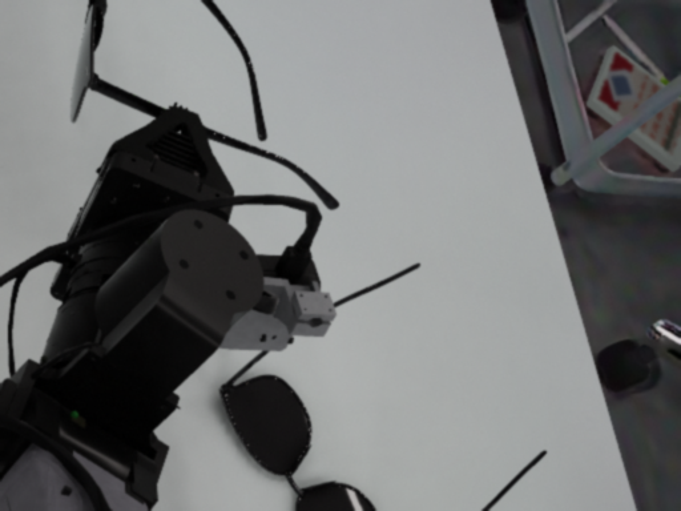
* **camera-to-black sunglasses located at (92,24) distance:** 1.4 m
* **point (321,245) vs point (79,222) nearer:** point (79,222)
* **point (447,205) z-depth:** 1.8 m
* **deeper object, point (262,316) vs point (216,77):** point (216,77)
